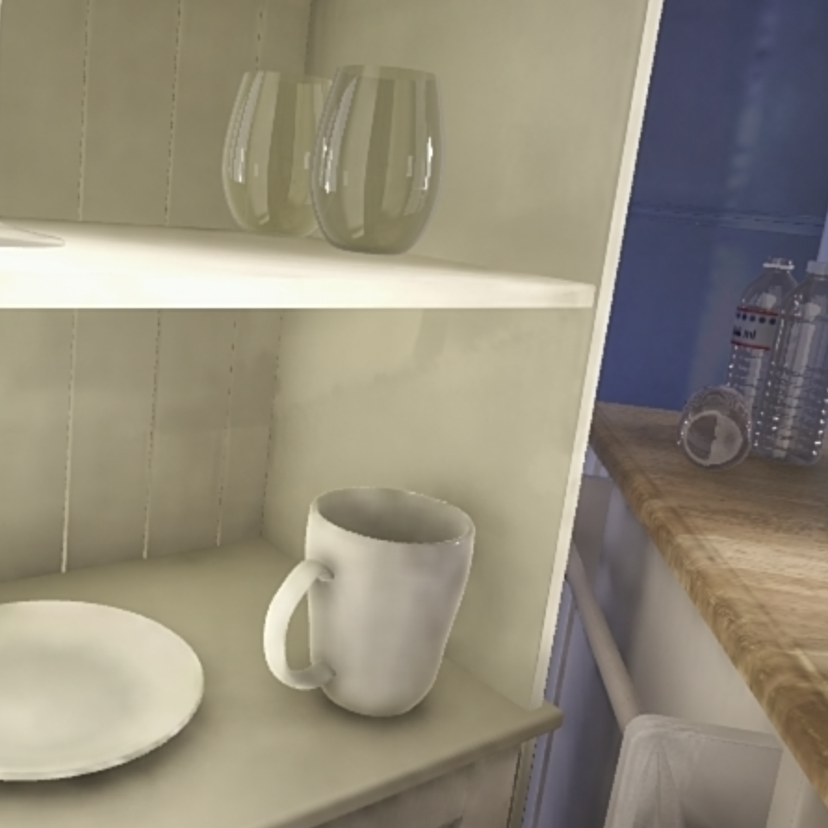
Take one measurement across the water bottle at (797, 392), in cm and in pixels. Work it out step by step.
Physical span ~ 18.4 cm
Opposite edges: (782, 462), (824, 274)
Span in the image = sqrt((824 - 782)**2 + (462 - 274)**2) = 193 px
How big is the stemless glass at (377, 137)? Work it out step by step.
Physical span ~ 10.5 cm
Opposite edges: (377, 64), (377, 253)
Span in the image = 253 - 64 = 189 px
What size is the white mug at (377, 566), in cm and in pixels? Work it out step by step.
Physical span ~ 13.0 cm
Opposite edges: (333, 701), (403, 490)
Span in the image = sqrt((403 - 333)**2 + (701 - 490)**2) = 222 px
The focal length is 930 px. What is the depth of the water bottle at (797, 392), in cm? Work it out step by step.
Distance from the camera = focal length * physical span / span in the image = 930 * 18.4 / 193 = 88.7 cm
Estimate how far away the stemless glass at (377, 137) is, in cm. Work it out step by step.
Distance from the camera = focal length * physical span / span in the image = 930 * 10.5 / 189 = 51.7 cm
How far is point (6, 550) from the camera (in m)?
0.64
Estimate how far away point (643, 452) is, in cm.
90.3
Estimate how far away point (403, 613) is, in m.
0.49
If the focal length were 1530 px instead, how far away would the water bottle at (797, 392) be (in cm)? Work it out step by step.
Distance from the camera = focal length * physical span / span in the image = 1530 * 18.4 / 193 = 145.9 cm
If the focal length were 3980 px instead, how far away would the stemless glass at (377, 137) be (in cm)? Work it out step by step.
Distance from the camera = focal length * physical span / span in the image = 3980 * 10.5 / 189 = 221.1 cm
